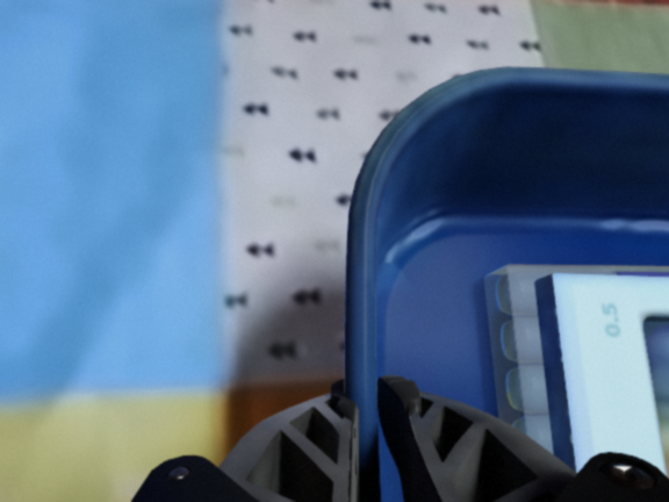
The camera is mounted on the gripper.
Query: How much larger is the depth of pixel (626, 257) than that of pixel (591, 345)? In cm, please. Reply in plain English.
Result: The distance from the camera to pixel (626, 257) exceeds that to pixel (591, 345) by 4.0 centimetres.
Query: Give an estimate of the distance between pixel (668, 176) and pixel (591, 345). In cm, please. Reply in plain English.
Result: Pixel (591, 345) lies at a distance from pixel (668, 176) of about 6.7 centimetres.
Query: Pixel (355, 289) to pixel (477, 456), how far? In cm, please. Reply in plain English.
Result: A string stretched from pixel (355, 289) to pixel (477, 456) would measure 3.9 centimetres.
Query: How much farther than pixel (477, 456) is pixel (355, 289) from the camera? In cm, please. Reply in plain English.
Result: Behind pixel (477, 456), at a greater camera distance, sits pixel (355, 289), by 2.4 centimetres.
